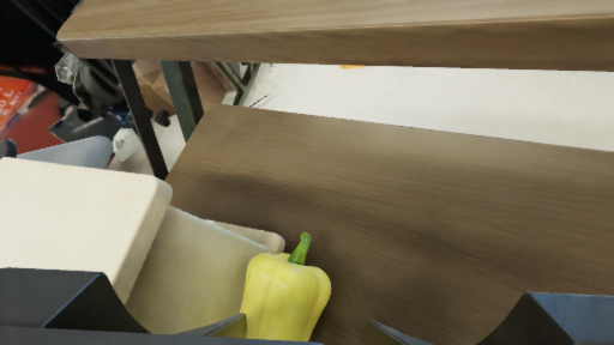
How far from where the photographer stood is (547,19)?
6.3 cm

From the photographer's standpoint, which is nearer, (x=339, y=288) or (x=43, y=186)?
(x=43, y=186)

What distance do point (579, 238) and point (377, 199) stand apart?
105mm

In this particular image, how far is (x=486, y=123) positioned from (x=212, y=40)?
3.292ft

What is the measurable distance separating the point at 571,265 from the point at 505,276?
3.0cm

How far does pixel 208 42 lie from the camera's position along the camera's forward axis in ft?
0.39

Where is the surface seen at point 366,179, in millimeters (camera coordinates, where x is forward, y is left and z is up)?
(203, -42, -5)

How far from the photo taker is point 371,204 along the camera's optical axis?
7.62 inches

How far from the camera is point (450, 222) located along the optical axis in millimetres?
171

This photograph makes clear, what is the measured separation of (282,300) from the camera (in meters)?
0.14

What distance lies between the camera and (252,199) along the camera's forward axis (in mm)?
231

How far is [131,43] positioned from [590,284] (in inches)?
10.15

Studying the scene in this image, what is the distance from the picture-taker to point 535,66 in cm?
7.4

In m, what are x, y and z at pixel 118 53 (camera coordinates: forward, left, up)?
(0.163, 0.109, 0.069)

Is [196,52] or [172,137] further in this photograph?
[172,137]

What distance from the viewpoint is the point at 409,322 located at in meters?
0.16

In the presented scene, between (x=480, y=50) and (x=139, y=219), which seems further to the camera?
(x=139, y=219)
